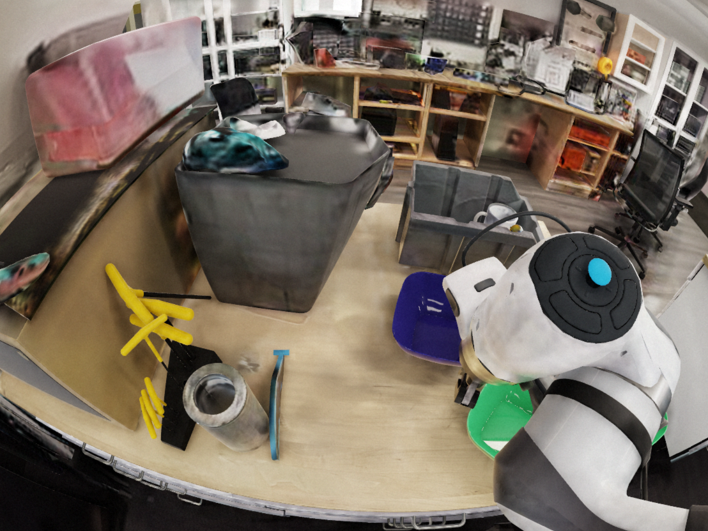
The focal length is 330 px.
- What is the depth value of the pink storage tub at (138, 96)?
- 504 mm
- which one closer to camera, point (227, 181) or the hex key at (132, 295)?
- the hex key at (132, 295)
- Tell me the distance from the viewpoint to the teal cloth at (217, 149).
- 485 mm
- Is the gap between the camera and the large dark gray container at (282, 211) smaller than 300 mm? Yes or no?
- no
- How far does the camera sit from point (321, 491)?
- 429 mm
